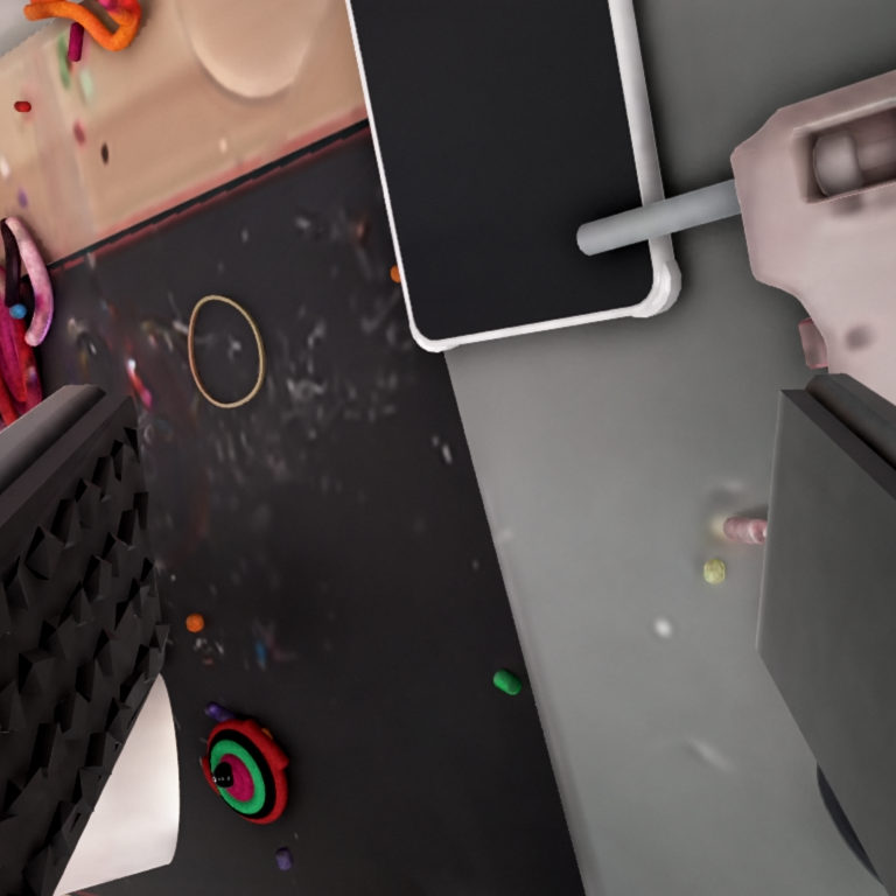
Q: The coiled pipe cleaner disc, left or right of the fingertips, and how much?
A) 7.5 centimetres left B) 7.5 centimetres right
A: A
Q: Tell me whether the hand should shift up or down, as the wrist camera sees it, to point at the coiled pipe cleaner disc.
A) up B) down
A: B
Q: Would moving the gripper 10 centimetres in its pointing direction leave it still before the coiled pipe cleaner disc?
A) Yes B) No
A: A
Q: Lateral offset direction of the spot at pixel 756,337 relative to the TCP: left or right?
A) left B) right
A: B
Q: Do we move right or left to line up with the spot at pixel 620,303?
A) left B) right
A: B
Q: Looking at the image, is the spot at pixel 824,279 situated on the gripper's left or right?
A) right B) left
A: A
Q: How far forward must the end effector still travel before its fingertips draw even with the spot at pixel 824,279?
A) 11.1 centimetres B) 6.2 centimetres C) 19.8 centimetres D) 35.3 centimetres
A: A
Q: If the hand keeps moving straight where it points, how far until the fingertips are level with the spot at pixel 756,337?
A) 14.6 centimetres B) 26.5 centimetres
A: A
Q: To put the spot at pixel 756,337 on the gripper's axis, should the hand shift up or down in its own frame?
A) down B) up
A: A
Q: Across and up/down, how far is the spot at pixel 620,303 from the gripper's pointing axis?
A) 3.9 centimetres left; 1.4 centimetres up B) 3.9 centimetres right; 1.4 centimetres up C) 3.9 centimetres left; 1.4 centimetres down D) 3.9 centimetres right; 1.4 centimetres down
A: D
